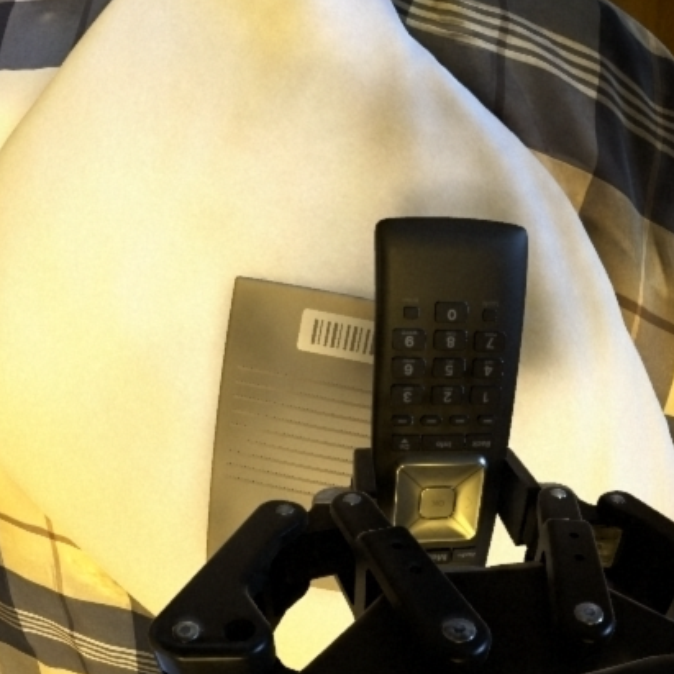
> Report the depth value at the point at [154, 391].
Roughly 23.1 cm.
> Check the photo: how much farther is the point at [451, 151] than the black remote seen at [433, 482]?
Roughly 6.8 cm.
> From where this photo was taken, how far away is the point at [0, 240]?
Roughly 22.3 cm.
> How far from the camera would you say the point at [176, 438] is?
Roughly 23.5 cm.
